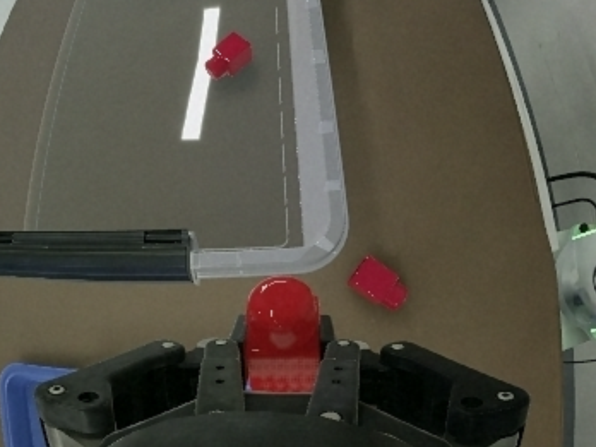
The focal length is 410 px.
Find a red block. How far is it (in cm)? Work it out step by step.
Pixel: (381, 278)
Edges: (370, 299), (390, 270)
Span in pixels = √((390 - 370)² + (299 - 270)²) = 35 px
Actual span ≈ 3.4 cm
Depth = focal length × actual span / span in pixels = 410 × 3.4 / 35 = 39.8 cm
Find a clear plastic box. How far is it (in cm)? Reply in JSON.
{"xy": [132, 148], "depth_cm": 46.3}
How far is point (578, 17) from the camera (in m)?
1.018
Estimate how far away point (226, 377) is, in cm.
10.0
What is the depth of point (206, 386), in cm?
9.4
